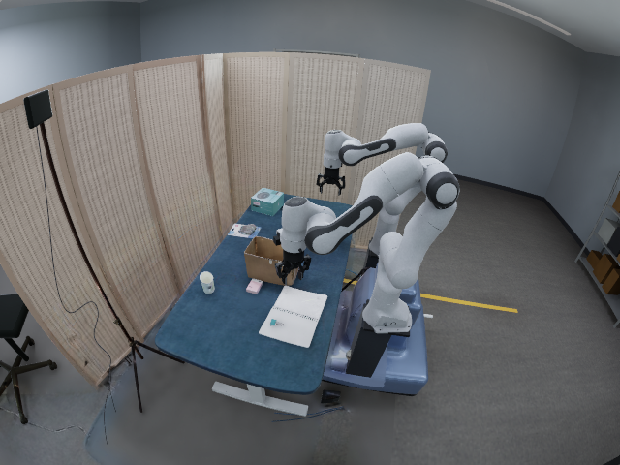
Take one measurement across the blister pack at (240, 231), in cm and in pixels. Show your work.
Physical size ≈ 17.7 cm
Opposite edges: (229, 231), (259, 231)
Apparent size = 259 - 229 = 30 px
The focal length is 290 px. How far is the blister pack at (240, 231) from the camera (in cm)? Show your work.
Distance from the camera = focal length · physical size / apparent size = 290 · 17.7 / 30 = 171.1 cm
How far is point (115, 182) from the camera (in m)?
1.282
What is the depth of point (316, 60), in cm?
181.5
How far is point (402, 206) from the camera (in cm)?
131.4
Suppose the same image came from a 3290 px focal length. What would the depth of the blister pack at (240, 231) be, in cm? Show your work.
Distance from the camera = focal length · physical size / apparent size = 3290 · 17.7 / 30 = 1941.1 cm
